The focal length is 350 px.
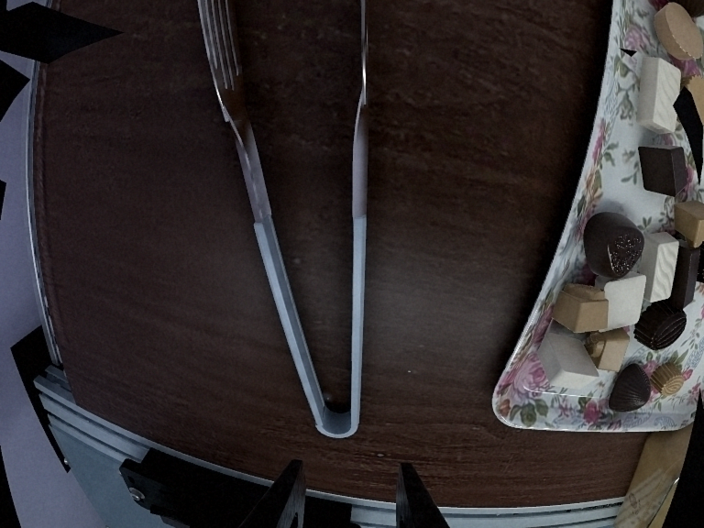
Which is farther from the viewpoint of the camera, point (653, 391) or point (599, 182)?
point (653, 391)

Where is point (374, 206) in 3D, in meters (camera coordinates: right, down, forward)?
(0.010, -0.025, 0.151)

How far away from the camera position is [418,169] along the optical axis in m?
0.144

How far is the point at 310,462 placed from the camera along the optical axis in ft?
0.708

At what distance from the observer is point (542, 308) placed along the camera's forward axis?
146 mm

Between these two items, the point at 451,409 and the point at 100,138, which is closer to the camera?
the point at 100,138

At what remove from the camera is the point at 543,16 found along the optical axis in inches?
4.45

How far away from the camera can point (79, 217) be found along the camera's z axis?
165 millimetres

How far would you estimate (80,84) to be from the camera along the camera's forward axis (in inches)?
5.41

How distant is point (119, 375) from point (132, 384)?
1.2cm

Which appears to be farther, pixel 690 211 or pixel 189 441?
pixel 189 441

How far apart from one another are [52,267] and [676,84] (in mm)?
372

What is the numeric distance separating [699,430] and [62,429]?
432 millimetres

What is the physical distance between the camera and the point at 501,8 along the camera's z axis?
11.5 centimetres

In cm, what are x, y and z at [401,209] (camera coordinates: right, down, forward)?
(2.2, -2.4, 15.1)

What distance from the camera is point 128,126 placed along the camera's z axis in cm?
14.5

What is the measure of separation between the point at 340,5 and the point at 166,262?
0.150 meters
